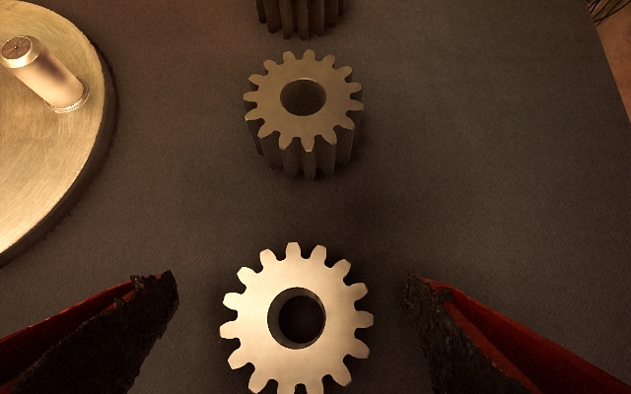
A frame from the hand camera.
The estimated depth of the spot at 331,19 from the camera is 15.7 cm.
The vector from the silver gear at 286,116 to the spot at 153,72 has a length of 7.9 cm.
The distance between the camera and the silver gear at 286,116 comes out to 11.5 cm.
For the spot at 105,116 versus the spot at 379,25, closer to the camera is the spot at 105,116.
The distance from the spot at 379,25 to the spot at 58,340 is 16.5 cm.
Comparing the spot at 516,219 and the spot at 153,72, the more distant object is the spot at 153,72.
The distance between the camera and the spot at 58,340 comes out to 6.2 cm.
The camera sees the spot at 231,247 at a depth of 12.5 cm.
